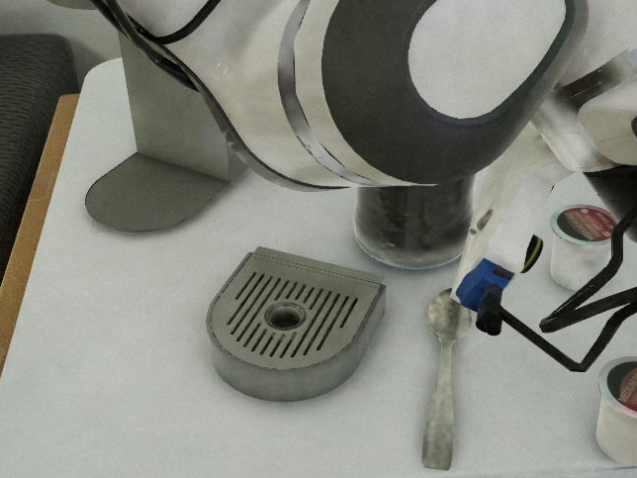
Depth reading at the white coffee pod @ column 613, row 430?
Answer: 50.1 cm
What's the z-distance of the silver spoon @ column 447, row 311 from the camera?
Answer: 61.5 cm
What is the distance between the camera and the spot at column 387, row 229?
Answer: 63.8 cm
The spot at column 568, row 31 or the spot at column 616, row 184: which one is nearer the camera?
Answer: the spot at column 568, row 31
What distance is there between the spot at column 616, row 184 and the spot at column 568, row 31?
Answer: 10.4 cm
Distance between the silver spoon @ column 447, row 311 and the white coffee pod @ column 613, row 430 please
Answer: 14.9 cm
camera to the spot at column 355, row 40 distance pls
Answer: 30.3 cm
